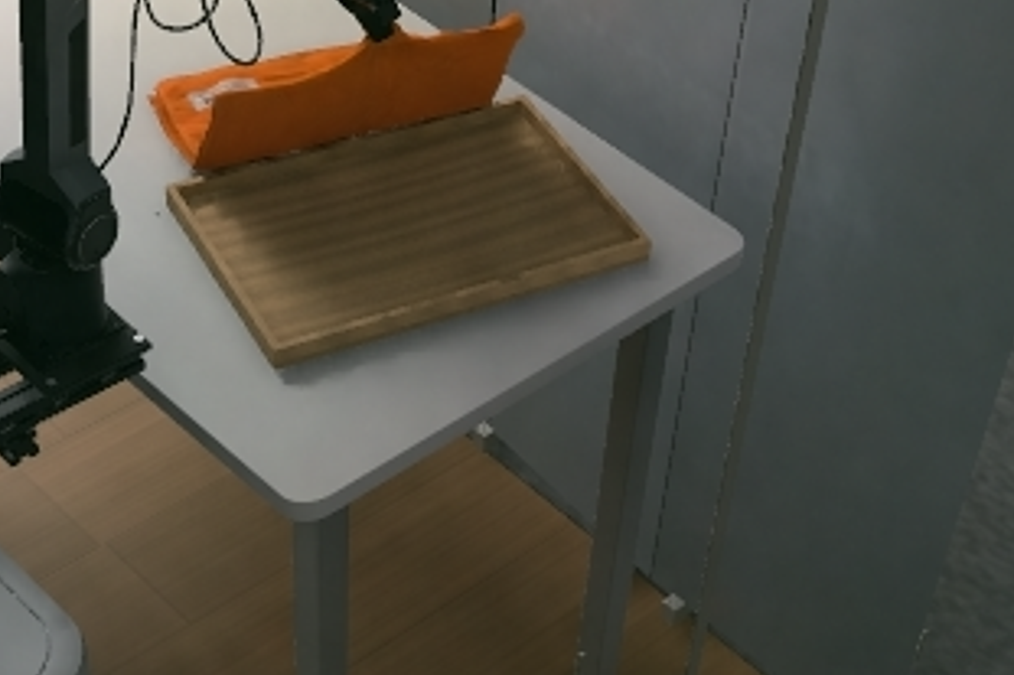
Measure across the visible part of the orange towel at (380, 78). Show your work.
Actual span ≈ 38.6 cm
Opposite edges: (163, 131), (514, 47)
Span in the image = √((514 − 163)² + (131 − 47)²) = 361 px
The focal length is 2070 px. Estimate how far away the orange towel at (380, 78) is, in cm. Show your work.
Depth = focal length × actual span / span in the image = 2070 × 38.6 / 361 = 221.3 cm
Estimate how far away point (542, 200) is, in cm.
213.7
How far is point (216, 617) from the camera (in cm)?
270.8
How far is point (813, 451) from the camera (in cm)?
240.9
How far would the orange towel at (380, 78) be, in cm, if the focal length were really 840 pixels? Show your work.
Depth = focal length × actual span / span in the image = 840 × 38.6 / 361 = 89.8 cm
